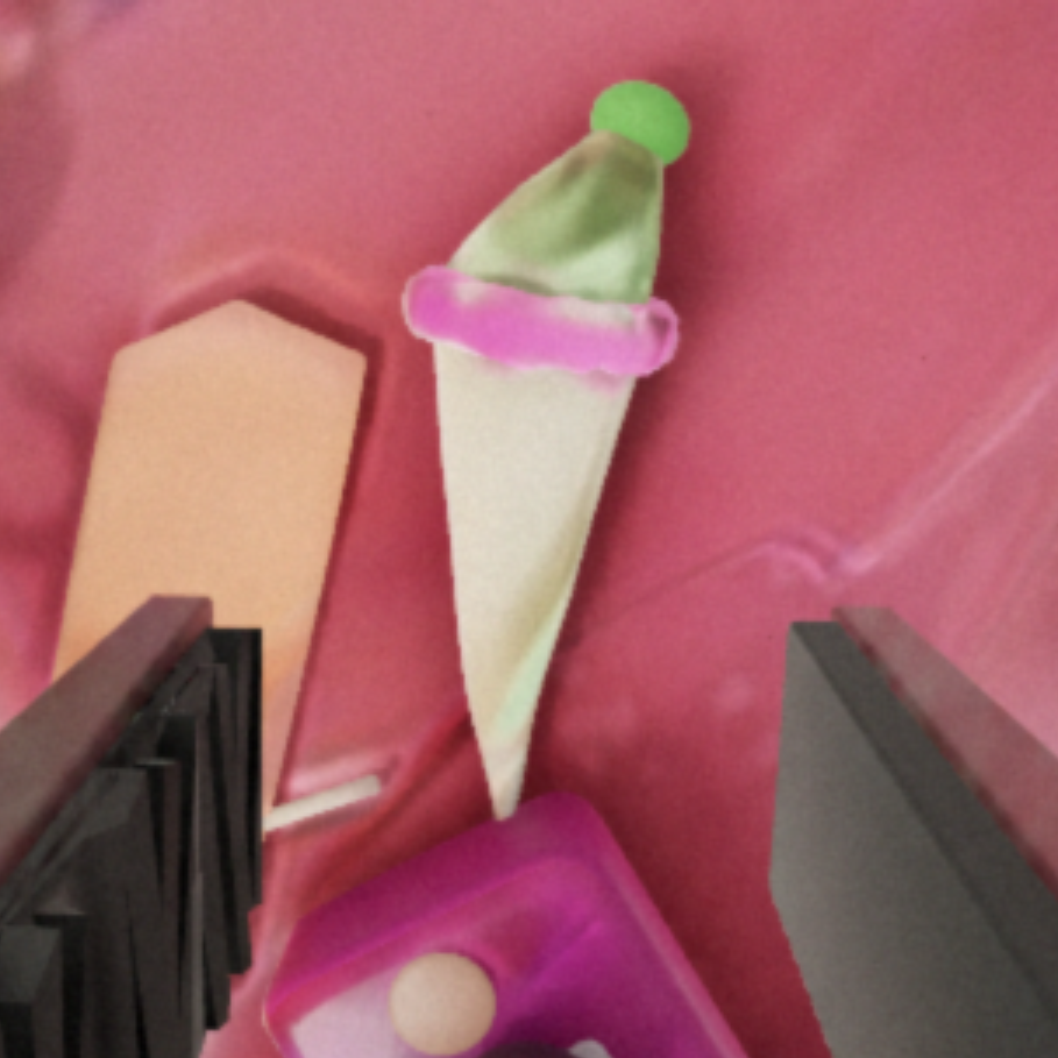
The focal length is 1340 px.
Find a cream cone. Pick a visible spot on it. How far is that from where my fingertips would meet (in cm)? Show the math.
Where the fingertips would meet: pixel (520, 753), depth ≈ 8.7 cm
Cream cone: pixel (567, 274), depth ≈ 18.7 cm
Forward = object depth − fingertip depth = 18.7 − 8.7 = 10.0 cm
Right of the fingertips ≈ 0.4 cm
Down from the fingertips ≈ -5.2 cm
Total distance = √(forward² + right² + down²) = √(10.0² + 0.4² + (-5.2)²) = 11.3 cm
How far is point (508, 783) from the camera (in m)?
0.220
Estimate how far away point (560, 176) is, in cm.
19.1
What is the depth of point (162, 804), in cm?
6.1
